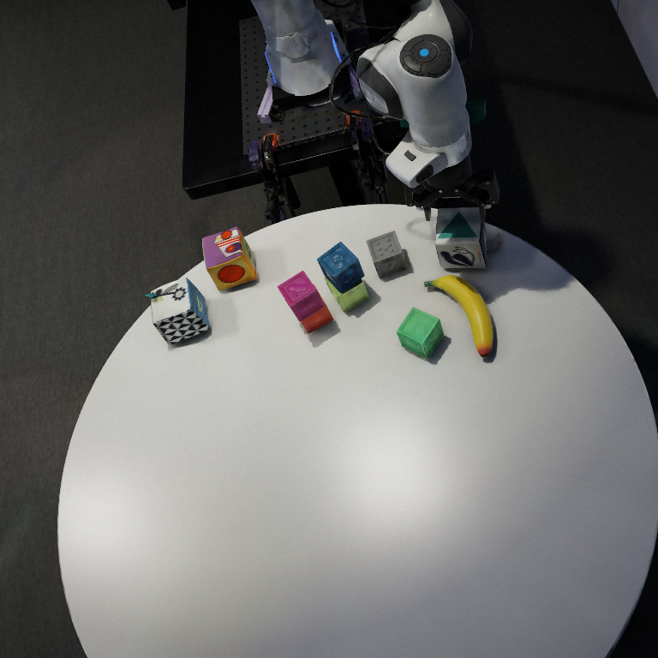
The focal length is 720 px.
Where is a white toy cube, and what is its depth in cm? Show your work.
Location: (468, 234)
Edge pixels: (468, 207), (468, 268)
Span in the image = 268 − 207 = 61 px
Physical span ≈ 10.6 cm
Depth = focal length × physical span / span in the image = 720 × 10.6 / 61 = 125.1 cm
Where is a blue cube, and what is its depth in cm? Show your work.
Location: (345, 264)
Edge pixels: (328, 250), (353, 283)
Span in the image = √((353 − 328)² + (283 − 250)²) = 41 px
Physical span ≈ 7.3 cm
Depth = focal length × physical span / span in the image = 720 × 7.3 / 41 = 128.2 cm
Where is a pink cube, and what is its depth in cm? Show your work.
Location: (306, 300)
Edge pixels: (290, 278), (312, 313)
Span in the image = √((312 − 290)² + (313 − 278)²) = 41 px
Physical span ≈ 7.3 cm
Depth = focal length × physical span / span in the image = 720 × 7.3 / 41 = 128.2 cm
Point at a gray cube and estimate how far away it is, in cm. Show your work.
Location: (388, 252)
Edge pixels: (380, 235), (393, 274)
Span in the image = √((393 − 380)² + (274 − 235)²) = 41 px
Physical span ≈ 7.4 cm
Depth = focal length × physical span / span in the image = 720 × 7.4 / 41 = 130.0 cm
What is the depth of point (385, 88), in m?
1.00
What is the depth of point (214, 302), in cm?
139.7
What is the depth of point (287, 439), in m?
1.21
